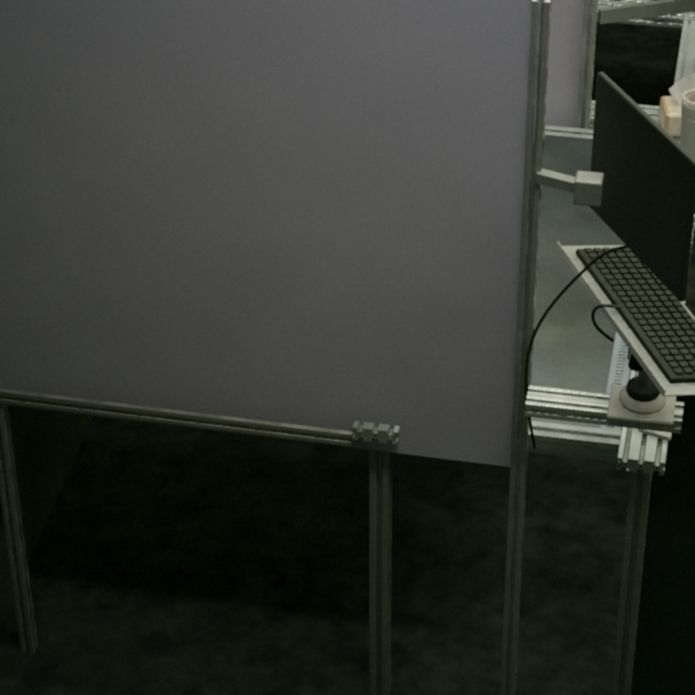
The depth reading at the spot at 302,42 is 12.2 feet.
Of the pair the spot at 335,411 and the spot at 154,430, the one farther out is the spot at 154,430.
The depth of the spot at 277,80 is 12.3 feet.
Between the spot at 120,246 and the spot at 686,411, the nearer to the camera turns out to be the spot at 120,246.
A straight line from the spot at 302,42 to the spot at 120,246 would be 1.9 feet long.
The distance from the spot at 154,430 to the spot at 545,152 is 4.0 feet.
